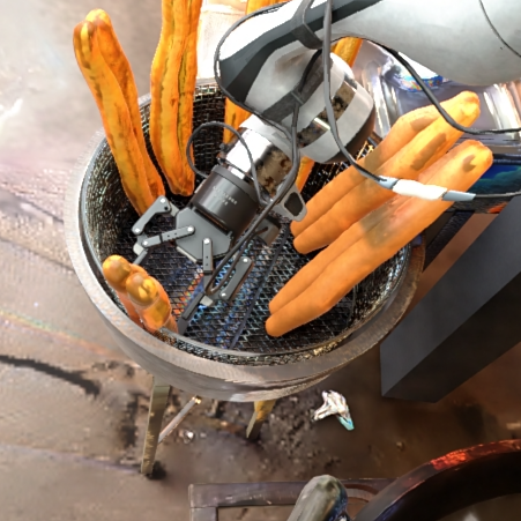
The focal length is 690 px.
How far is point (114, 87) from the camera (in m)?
0.859
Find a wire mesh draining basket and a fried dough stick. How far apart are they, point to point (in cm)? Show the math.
Wire mesh draining basket: at (347, 332), depth ~ 81.4 cm
Fried dough stick: at (188, 1), depth ~ 87.3 cm
Gap in the image plane ~ 45.1 cm
Depth gap = 87.3 - 81.4 = 5.9 cm
Straight-line distance = sqrt(gap in the image plane**2 + depth gap**2) = sqrt(45.1**2 + 5.9**2) = 45.5 cm
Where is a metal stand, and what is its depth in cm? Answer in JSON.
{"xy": [158, 386], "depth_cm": 98.5}
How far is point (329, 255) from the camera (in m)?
0.942
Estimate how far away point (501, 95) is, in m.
1.220
